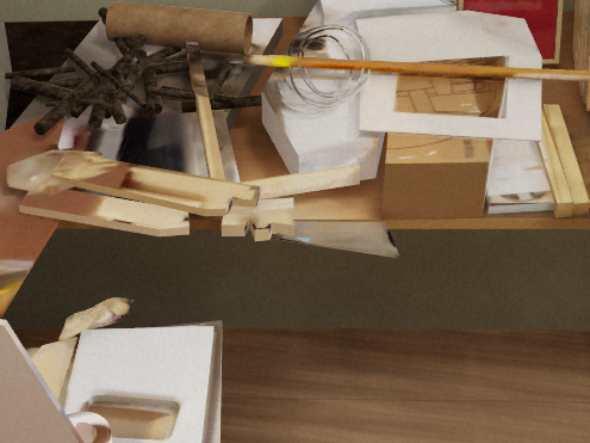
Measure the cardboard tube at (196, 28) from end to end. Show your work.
Real span ≈ 24.6 cm
Opposite edges: (106, 20), (252, 34)
Span in the image = √((252 − 106)² + (34 − 20)²) = 147 px
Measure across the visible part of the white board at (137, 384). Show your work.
Real span ≈ 18.7 cm
Opposite edges: (69, 384), (208, 384)
Span in the image = 208 − 69 = 139 px
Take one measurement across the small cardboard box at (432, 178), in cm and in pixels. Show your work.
Real span ≈ 14.3 cm
Opposite edges: (385, 175), (487, 182)
Span in the image = √((487 − 385)² + (182 − 175)²) = 102 px
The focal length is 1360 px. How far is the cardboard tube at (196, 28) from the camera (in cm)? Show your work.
Distance = focal length × real span / span in the image = 1360 × 24.6 / 147 = 227.6 cm
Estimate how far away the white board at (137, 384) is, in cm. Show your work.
Distance = focal length × real span / span in the image = 1360 × 18.7 / 139 = 183.0 cm
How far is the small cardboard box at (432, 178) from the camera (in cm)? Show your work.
Distance = focal length × real span / span in the image = 1360 × 14.3 / 102 = 190.7 cm
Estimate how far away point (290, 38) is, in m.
2.359
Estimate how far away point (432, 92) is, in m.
2.024
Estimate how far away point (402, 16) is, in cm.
219.2
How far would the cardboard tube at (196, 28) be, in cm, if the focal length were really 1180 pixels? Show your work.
Distance = focal length × real span / span in the image = 1180 × 24.6 / 147 = 197.5 cm
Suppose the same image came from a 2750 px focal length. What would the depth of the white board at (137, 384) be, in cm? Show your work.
Distance = focal length × real span / span in the image = 2750 × 18.7 / 139 = 370.0 cm
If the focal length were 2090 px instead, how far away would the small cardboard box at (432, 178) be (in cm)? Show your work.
Distance = focal length × real span / span in the image = 2090 × 14.3 / 102 = 293.0 cm
